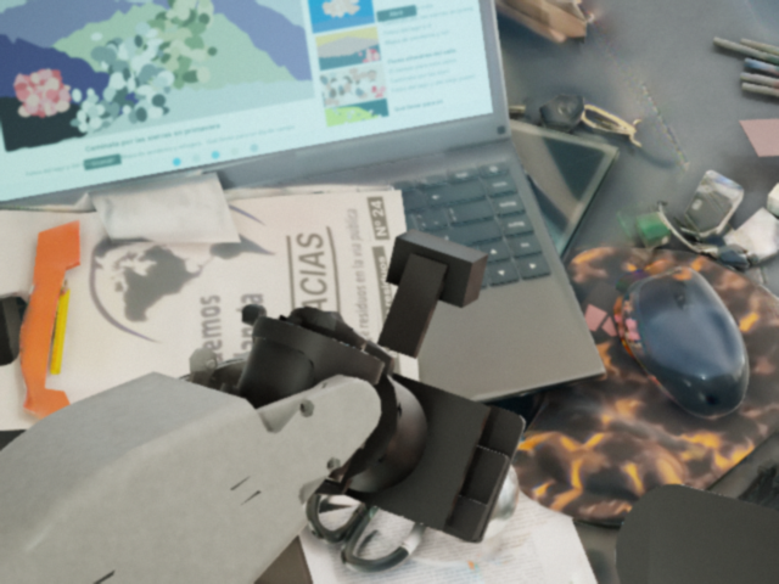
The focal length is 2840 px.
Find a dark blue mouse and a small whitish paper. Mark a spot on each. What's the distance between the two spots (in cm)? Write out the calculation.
Dark blue mouse: at (677, 353), depth ≈ 162.8 cm
Small whitish paper: at (169, 222), depth ≈ 169.1 cm
Offset across the image ≈ 30.6 cm
Depth offset = 169.1 − 162.8 = 6.3 cm
Total distance = √(offset across the image² + depth offset²) = √(30.6² + 6.3²) = 31.2 cm
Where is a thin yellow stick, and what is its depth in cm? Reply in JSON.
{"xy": [62, 309], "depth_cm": 164.9}
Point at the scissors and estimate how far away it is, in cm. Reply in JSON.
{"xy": [384, 563], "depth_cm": 155.1}
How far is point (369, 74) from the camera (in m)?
1.733
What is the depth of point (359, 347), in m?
1.286
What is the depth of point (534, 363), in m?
1.629
